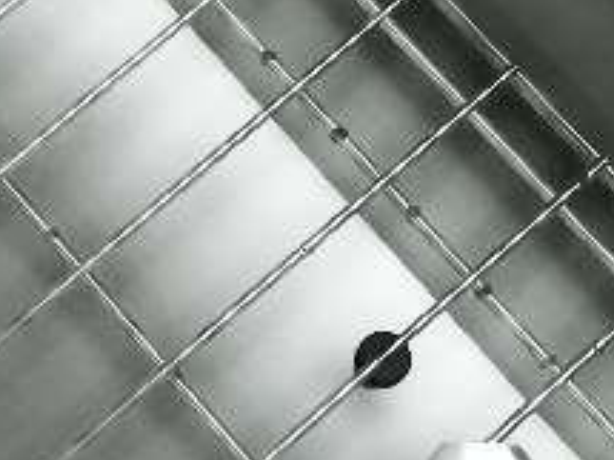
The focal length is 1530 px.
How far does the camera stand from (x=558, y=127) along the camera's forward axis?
327 millimetres

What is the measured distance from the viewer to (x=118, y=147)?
340 mm

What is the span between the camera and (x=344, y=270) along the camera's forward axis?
1.110 ft

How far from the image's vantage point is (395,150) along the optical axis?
1.124 feet

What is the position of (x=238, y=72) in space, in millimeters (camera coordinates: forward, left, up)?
(344, 15, 35)

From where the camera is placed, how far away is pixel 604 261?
0.323 meters

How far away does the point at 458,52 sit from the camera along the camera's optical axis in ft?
1.118

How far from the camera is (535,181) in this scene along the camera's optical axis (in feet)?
1.064

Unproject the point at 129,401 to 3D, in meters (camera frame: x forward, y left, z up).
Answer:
(0.307, 0.036, -0.035)

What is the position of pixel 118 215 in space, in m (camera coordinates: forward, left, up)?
(0.338, 0.042, 0.003)

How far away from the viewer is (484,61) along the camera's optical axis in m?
0.339

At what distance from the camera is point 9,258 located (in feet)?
1.100
